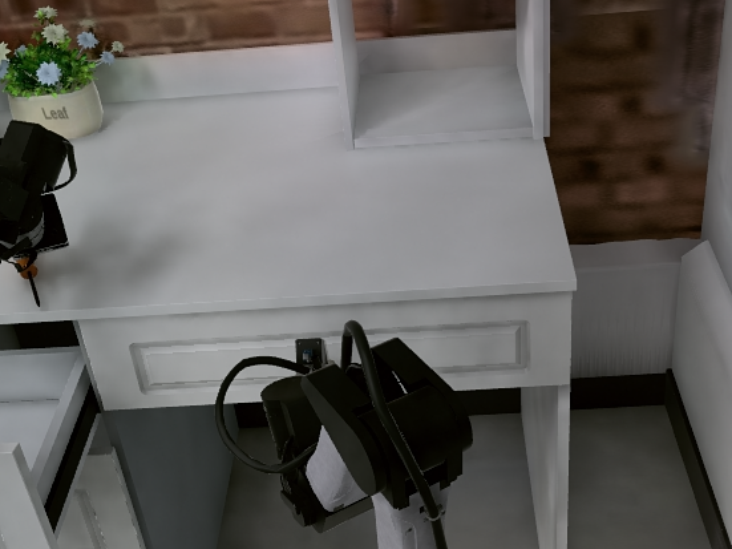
How far away from the viewer does the white shelf hutch at <445, 83> sit? I need it in m. ~1.72 m
What's the camera's distance to the spot at pixel <384, 383>? I need it in m. ~0.91 m
From the camera's point of view, is the spot at pixel <686, 420> more than 1 m away? Yes
Does the gap between the lens and the flowers at <76, 89> exceed 3 m? No
Quick one: depth of the spot at pixel <191, 540>? I need it in m. ~1.80 m
What is the depth value of the spot at pixel <618, 410>? I need it in m. ~2.18 m
From the spot at pixel <490, 484>, how far is the flowers at <76, 89>? I need it in m. ~1.05 m
